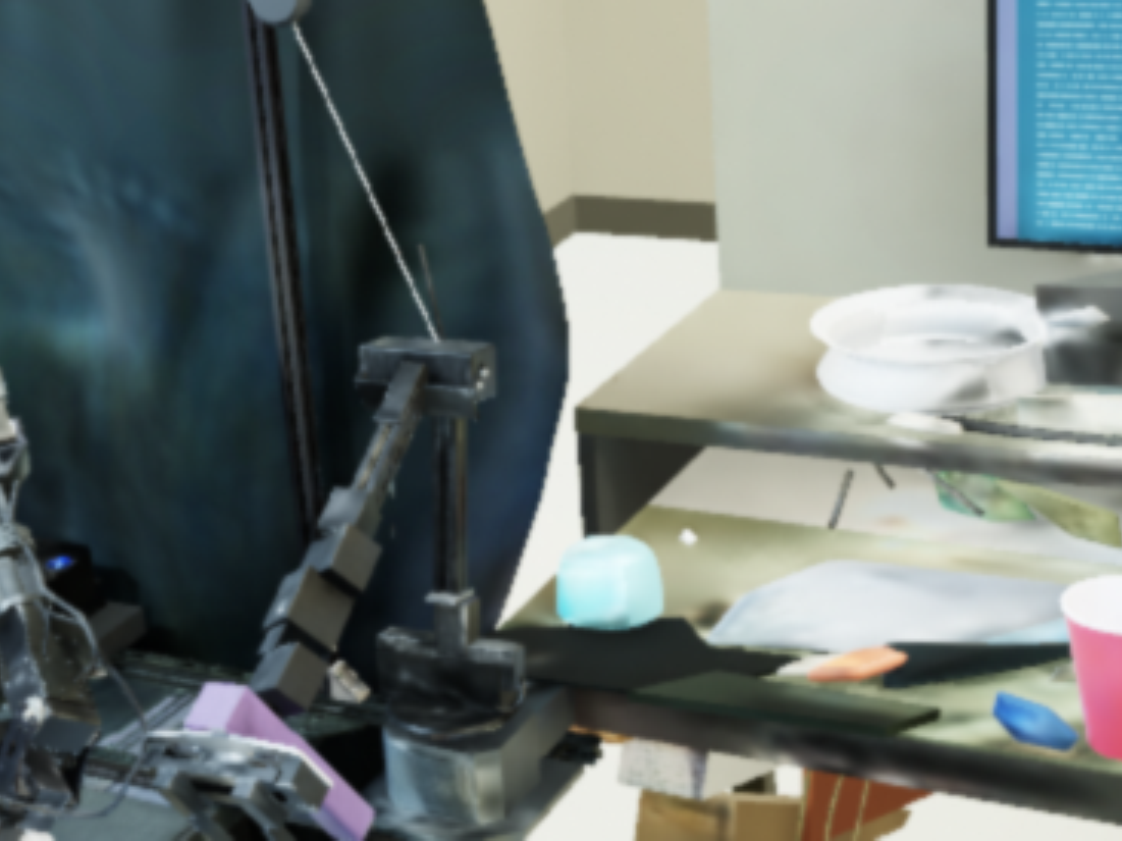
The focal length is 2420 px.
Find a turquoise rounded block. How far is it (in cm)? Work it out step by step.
Pixel: (588, 579)
Edges: (557, 582), (660, 582)
Size in pixels = 660 - 557 = 103 px
True size: about 9.0 cm
Depth = focal length * true size / size in pixels = 2420 * 9.0 / 103 = 211.5 cm
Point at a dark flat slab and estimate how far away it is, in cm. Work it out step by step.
Pixel: (726, 686)
Edges: (661, 684), (928, 722)
Size in pixels = sqrt((928 - 661)^2 + (722 - 684)^2) = 270 px
True size: about 21.4 cm
Depth = focal length * true size / size in pixels = 2420 * 21.4 / 270 = 191.8 cm
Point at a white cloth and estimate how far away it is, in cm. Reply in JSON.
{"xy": [927, 607], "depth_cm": 208.6}
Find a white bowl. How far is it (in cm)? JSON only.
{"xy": [964, 331], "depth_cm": 227.5}
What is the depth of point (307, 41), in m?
2.017
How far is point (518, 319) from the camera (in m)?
2.087
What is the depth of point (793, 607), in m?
2.114
